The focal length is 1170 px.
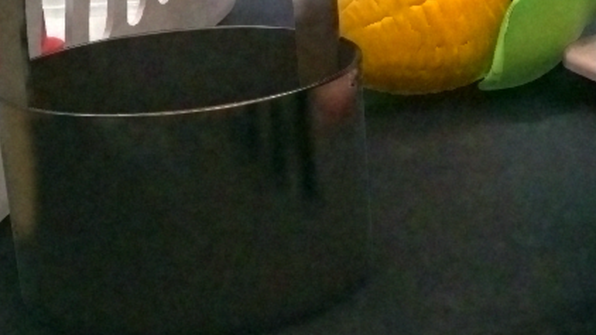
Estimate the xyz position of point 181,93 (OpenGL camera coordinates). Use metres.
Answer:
(-0.020, 0.013, -0.206)

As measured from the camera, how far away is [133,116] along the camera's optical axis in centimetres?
15.1

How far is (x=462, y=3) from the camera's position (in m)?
0.248

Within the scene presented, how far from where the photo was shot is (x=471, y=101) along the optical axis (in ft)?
0.876

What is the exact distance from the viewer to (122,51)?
0.201 m

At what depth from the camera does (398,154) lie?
23.4cm

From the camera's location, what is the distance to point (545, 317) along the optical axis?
161 mm

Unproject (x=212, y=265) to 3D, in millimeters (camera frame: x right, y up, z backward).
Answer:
(-11, -13, -158)

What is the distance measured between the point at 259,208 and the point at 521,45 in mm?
112

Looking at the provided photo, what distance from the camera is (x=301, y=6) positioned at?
19.2 centimetres

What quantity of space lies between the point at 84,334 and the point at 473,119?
4.55 inches

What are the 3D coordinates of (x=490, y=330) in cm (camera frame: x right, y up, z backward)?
(2.6, -2.2, -15.9)

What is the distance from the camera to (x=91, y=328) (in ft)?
0.539

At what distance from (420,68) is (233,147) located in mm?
104

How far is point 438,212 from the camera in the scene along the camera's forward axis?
0.662 feet
